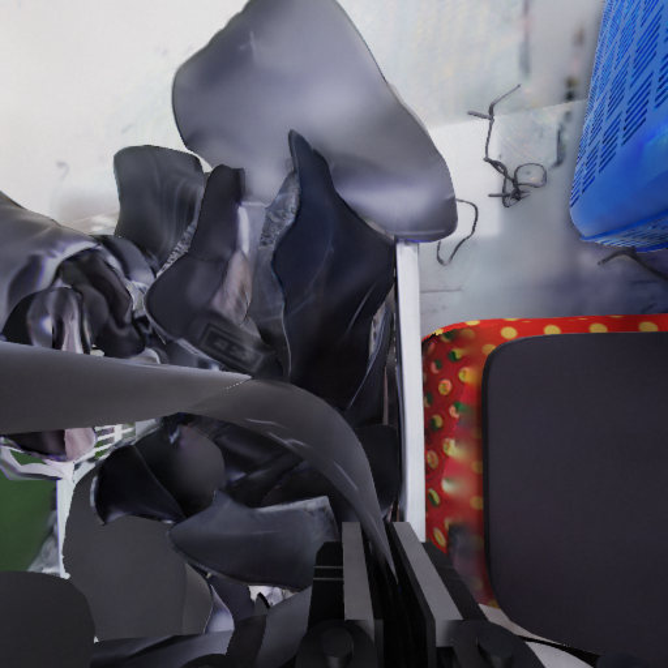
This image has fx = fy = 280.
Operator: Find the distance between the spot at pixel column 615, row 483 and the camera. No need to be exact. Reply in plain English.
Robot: Maybe 22 cm.
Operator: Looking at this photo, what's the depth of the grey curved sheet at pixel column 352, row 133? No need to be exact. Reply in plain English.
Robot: Its depth is about 23 cm.
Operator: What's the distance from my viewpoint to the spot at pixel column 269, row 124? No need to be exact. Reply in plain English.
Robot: Its depth is about 24 cm.
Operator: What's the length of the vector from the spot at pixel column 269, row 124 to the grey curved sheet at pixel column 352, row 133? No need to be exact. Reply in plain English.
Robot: About 7 cm, straight-line.
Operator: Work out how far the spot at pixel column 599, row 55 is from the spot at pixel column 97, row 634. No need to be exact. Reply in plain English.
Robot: My estimate is 86 cm.
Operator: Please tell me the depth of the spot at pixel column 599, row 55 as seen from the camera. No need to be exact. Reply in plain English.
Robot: About 37 cm.
